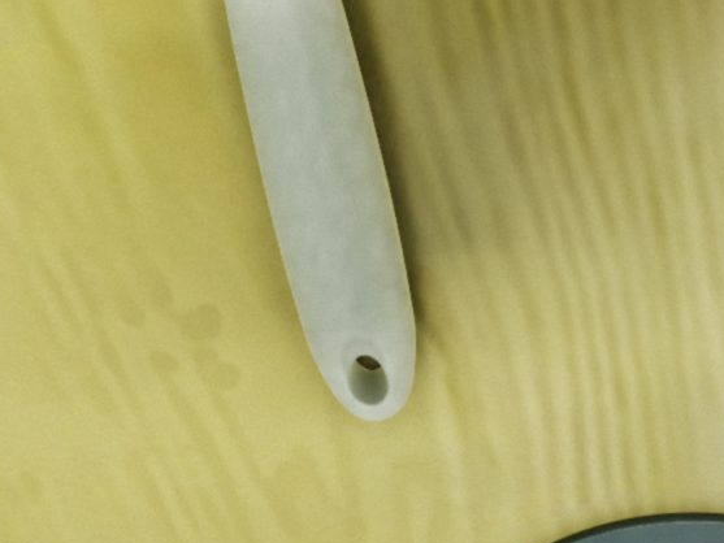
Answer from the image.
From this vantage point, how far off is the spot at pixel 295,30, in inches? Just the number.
10.1

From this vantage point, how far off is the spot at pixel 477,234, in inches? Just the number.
11.6

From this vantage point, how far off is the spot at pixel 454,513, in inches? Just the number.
13.1

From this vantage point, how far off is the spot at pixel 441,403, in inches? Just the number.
12.5

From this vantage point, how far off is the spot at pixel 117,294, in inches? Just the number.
12.5

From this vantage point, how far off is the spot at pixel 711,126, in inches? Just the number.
10.9

